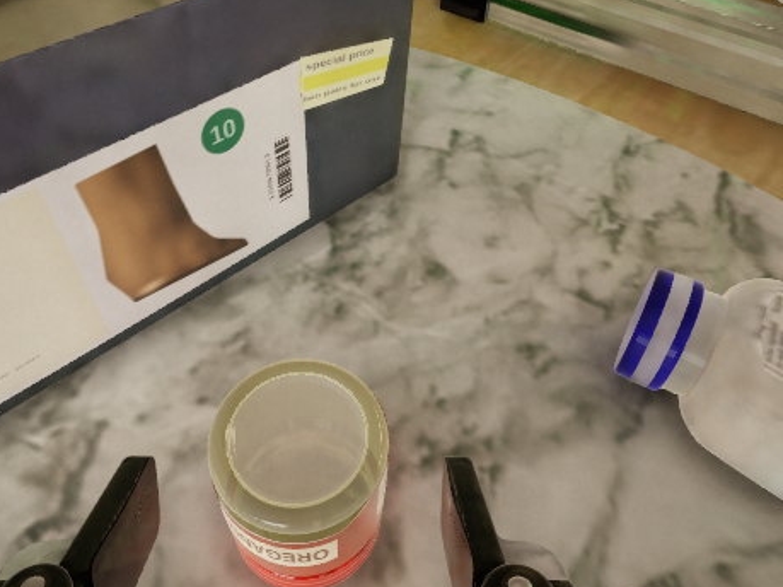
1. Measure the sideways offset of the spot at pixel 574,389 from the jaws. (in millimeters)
Right by 91 millimeters.
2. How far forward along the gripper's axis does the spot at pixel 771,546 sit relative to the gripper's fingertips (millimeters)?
11 millimeters.
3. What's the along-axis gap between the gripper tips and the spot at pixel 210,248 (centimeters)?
7.7 centimeters.
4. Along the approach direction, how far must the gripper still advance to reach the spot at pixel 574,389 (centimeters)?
5.3 centimeters.
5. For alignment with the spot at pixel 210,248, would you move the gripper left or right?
Left.
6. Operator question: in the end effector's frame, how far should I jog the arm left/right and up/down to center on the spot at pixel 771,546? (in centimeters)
Right by 13.6 centimeters, down by 3.2 centimeters.
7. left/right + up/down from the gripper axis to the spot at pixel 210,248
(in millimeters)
Left by 38 millimeters, up by 39 millimeters.
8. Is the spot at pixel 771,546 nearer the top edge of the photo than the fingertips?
No.
